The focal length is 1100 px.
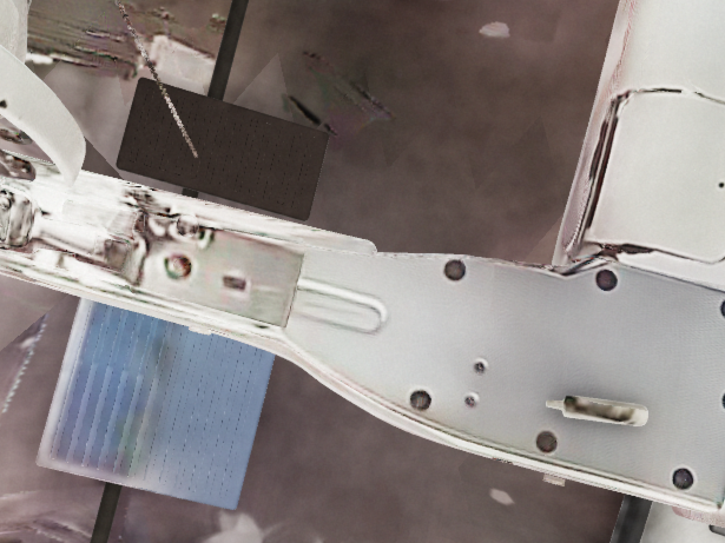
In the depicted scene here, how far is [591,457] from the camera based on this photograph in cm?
41.4

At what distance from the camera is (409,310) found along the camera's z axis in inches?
16.41

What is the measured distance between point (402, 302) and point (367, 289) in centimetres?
1.4

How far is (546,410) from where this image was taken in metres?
0.415

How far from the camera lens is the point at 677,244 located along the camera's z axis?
1.396 feet

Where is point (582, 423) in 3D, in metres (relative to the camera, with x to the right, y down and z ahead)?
(0.084, 0.058, 0.415)

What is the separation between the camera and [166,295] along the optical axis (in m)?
0.408

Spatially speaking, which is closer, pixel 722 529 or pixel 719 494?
pixel 719 494

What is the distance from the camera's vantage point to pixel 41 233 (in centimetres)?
40.5

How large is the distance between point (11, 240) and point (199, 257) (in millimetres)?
70

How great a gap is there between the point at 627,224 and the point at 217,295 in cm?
16.0

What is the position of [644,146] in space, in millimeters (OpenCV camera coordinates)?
(110, -49, 436)

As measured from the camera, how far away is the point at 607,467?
1.357ft

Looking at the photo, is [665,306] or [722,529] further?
[722,529]

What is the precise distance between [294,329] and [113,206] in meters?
0.080

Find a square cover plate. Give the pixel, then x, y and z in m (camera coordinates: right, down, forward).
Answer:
(723, 144), at (0.139, -0.049, 0.430)

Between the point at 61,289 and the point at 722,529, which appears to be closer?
the point at 61,289

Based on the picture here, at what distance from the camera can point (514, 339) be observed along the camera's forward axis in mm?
417
